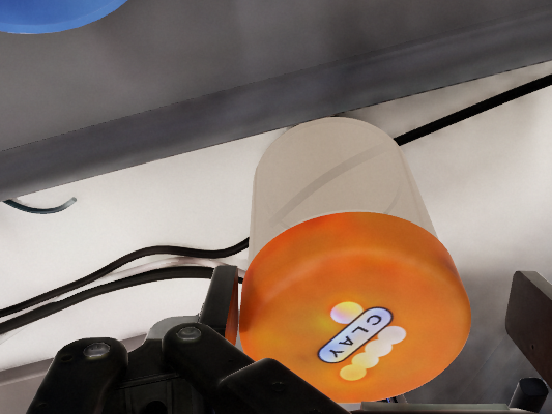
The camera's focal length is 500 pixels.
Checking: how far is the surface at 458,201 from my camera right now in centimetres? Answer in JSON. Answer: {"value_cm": 23.1}
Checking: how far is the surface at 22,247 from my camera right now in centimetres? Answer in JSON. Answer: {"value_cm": 24.8}
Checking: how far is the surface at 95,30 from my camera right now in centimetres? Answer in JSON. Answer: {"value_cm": 18.2}
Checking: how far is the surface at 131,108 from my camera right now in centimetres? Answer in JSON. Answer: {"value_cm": 20.0}
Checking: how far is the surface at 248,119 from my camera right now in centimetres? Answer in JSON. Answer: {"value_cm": 18.5}
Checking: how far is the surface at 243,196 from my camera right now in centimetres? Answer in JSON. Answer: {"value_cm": 22.9}
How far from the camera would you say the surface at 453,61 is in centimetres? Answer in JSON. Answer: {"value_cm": 17.4}
